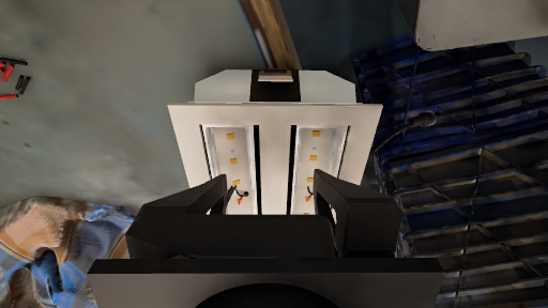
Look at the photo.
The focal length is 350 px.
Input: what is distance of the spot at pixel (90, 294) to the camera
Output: 28.6 cm.
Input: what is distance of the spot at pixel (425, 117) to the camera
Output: 27.4 cm.
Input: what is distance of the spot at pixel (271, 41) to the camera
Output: 18.5 cm.
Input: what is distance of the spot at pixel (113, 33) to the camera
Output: 18.2 cm.
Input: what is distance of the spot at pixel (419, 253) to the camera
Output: 60.9 cm.
